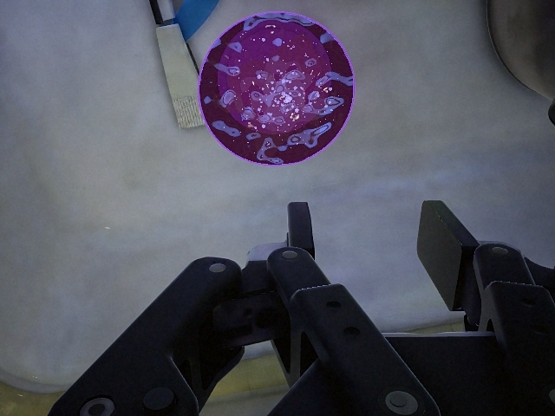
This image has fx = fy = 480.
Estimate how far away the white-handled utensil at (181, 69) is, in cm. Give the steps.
Actual span: about 8.5 cm
Edge pixels: (171, 25), (195, 126)
Span in the image = sqrt((195 - 171)^2 + (126 - 25)^2) = 104 px
Distance from the camera = focal length * actual span / span in the image = 480 * 8.5 / 104 = 39.2 cm
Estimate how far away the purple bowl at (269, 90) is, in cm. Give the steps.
Actual span: about 12.2 cm
Edge pixels: (197, 88), (355, 88)
Span in the image = 355 - 197 = 158 px
Distance from the camera = focal length * actual span / span in the image = 480 * 12.2 / 158 = 37.1 cm
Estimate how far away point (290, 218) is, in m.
0.154
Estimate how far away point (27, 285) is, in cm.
40.3
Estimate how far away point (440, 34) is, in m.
0.405
